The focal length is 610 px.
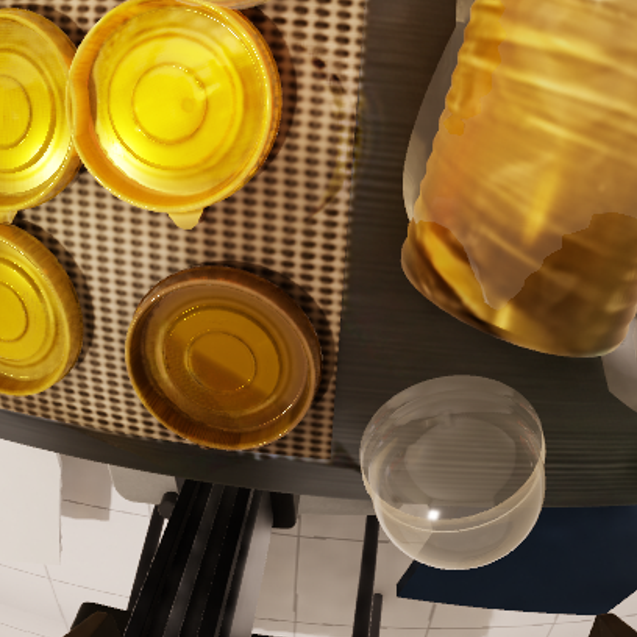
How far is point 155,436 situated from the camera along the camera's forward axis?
0.757 ft

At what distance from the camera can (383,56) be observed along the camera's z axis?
0.17m

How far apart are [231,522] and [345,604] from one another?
2.485 ft

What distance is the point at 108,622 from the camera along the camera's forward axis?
3.95 inches

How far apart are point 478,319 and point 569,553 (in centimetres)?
61.0

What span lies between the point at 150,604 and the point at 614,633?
1.800ft

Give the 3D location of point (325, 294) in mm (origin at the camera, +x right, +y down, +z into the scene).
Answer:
(2, -8, 199)

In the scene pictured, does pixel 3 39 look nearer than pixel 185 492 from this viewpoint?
Yes

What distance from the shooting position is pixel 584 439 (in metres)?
0.22

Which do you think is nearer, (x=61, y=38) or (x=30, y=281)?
(x=61, y=38)

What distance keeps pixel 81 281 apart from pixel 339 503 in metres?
0.75

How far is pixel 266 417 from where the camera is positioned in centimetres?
21.7

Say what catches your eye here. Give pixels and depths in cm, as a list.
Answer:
- clear plastic dome [434,501]: 18.1 cm

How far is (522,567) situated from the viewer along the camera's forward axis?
0.63 meters

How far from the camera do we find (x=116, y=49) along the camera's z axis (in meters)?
0.17

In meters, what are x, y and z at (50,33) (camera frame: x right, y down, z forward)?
(-0.085, -0.085, 0.161)

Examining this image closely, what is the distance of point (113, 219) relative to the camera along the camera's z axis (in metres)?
0.19
